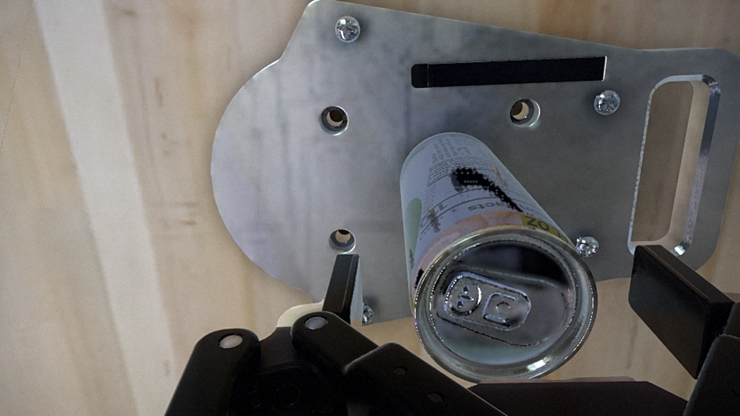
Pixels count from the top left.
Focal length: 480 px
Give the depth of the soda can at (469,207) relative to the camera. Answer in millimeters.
146 mm.
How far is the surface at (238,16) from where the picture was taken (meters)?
0.261 m.
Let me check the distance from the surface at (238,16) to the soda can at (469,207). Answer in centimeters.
18.4 cm.
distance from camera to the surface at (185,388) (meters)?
0.092 m.
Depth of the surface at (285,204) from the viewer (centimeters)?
27.2 cm.
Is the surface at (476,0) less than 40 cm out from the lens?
Yes.
